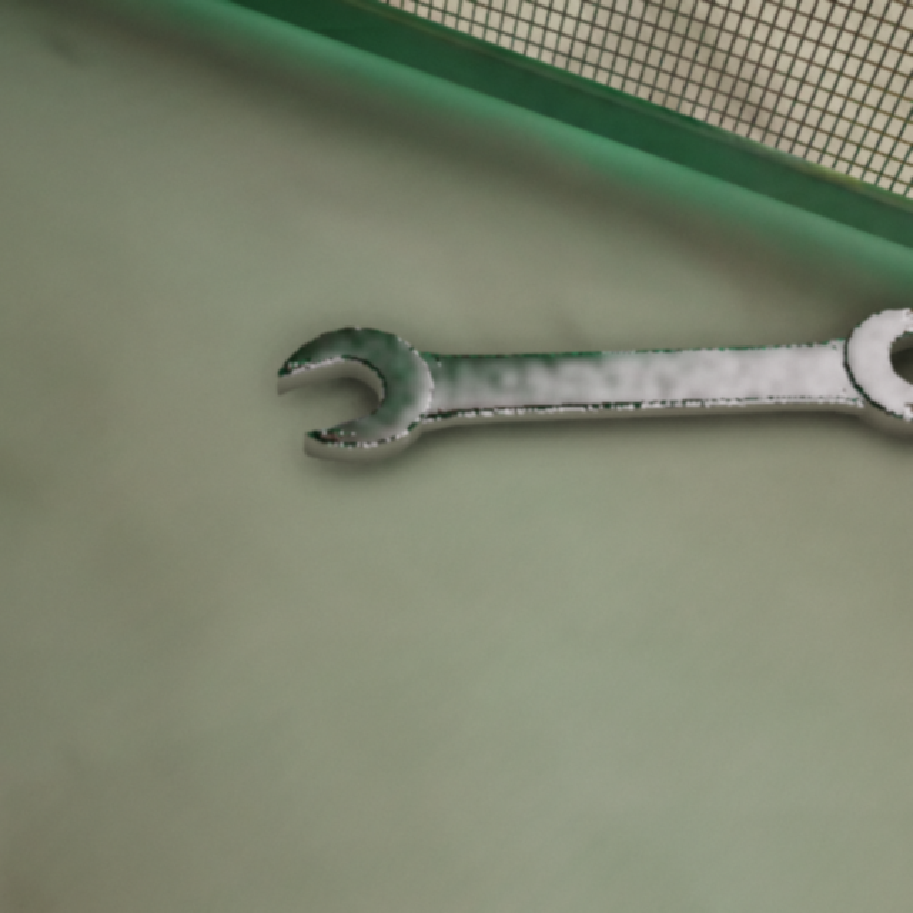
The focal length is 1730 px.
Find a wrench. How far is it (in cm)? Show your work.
Position in the image: (808, 384)
Endpoints: (378, 394), (900, 377)
Apparent span = √((900 − 378)² + (394 − 377)²) = 522 px
True span ≈ 8.6 cm
Distance from the camera = focal length × true span / apparent span = 1730 × 8.6 / 522 = 28.5 cm
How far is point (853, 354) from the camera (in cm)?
28.6
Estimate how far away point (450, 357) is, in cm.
27.8
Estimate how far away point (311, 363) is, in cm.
27.3
